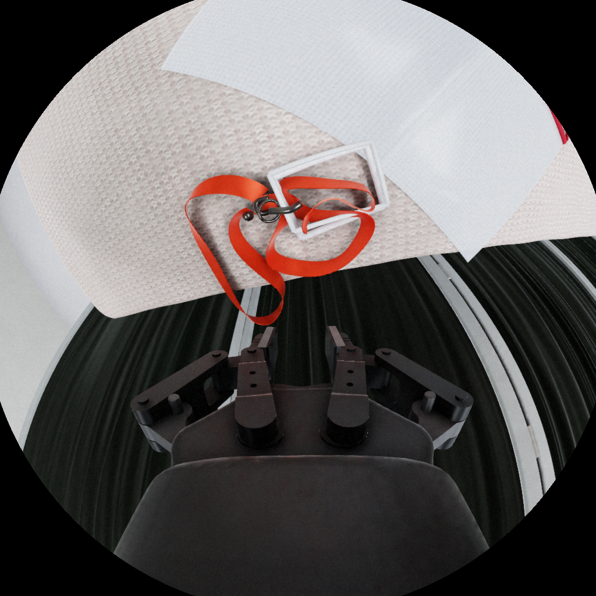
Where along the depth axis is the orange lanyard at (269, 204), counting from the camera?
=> 5.5 inches
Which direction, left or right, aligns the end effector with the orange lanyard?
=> left
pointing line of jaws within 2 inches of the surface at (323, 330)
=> no
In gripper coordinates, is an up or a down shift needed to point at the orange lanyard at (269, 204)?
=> up
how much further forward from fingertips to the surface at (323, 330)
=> 9.8 inches
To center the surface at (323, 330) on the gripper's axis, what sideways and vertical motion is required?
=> right: 1.7 inches, then down: 3.4 inches
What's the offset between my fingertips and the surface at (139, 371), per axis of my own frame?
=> left: 14.2 inches, then down: 7.0 inches, then forward: 7.4 inches
